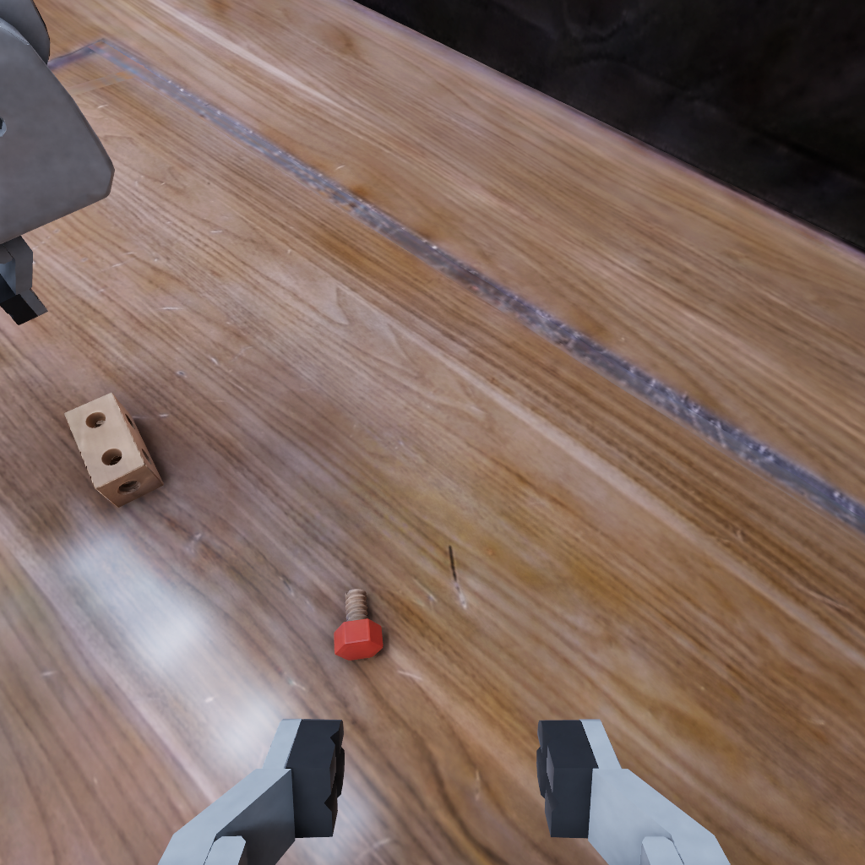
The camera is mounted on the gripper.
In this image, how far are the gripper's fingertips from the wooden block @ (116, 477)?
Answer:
about 26.7 cm
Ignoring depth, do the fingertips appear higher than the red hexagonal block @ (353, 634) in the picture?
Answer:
no
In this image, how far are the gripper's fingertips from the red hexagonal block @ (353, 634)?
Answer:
about 16.2 cm
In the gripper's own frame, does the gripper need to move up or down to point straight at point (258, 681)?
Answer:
down
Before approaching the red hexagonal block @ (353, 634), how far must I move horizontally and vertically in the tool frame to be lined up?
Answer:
left: 4.4 cm and down: 5.9 cm
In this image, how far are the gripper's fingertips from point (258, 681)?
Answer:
about 19.8 cm
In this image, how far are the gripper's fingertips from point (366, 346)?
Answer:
about 31.6 cm
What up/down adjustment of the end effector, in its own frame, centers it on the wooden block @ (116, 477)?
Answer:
up: 1.3 cm
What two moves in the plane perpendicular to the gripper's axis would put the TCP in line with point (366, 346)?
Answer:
left: 5.2 cm and up: 8.5 cm
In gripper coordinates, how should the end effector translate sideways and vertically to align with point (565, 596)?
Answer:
right: 7.8 cm and down: 5.9 cm
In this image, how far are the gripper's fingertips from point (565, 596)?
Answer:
about 20.9 cm
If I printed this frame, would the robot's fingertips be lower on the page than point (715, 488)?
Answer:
yes
